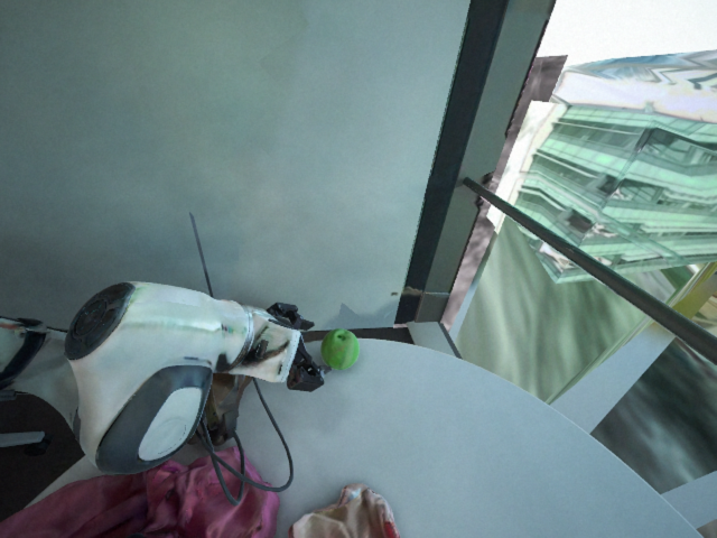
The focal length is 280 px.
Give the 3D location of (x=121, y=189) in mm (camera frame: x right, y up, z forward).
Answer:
(-889, 296, 1058)

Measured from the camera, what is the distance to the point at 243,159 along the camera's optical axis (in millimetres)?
1066

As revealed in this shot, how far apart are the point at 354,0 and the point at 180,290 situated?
3.397 feet

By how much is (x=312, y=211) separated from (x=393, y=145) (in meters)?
0.432

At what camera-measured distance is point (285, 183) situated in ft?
3.742

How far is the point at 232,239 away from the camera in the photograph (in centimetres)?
124.1

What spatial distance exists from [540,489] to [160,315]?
586mm

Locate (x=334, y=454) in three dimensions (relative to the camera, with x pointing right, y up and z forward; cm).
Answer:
(-3.9, -29.8, 45.4)

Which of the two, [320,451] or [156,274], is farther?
[156,274]

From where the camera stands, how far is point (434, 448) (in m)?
0.476

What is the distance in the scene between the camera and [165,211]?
1.127 meters

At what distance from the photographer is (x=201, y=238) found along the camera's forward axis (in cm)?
121.5

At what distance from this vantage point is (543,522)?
1.340 feet

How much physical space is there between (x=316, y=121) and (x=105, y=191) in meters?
0.827

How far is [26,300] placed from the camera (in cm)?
124.9

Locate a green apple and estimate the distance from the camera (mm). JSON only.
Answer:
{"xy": [337, 349], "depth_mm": 546}

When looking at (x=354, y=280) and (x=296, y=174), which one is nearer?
(x=296, y=174)

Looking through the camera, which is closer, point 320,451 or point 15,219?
point 320,451
